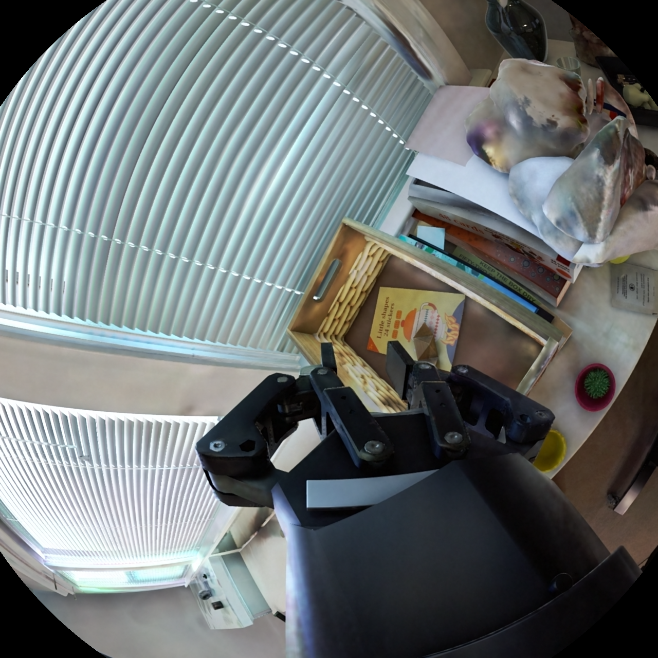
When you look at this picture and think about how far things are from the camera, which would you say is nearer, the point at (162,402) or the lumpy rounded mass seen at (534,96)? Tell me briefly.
The lumpy rounded mass seen at (534,96), by the look of it.
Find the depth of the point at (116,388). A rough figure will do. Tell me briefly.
Around 33 cm.
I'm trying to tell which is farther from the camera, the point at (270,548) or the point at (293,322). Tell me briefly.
The point at (270,548) is deeper.
